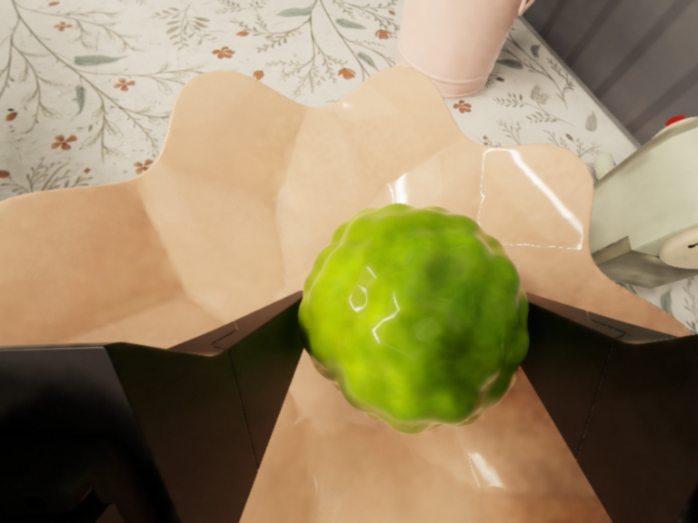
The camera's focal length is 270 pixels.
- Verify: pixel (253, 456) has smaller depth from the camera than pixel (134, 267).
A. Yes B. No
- A
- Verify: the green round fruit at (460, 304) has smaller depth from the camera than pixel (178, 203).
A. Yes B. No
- A
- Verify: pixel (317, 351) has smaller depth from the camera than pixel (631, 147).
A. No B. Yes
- B
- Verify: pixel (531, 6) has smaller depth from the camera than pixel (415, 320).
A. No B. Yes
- A
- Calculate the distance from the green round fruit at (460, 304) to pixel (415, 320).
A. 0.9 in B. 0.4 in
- B
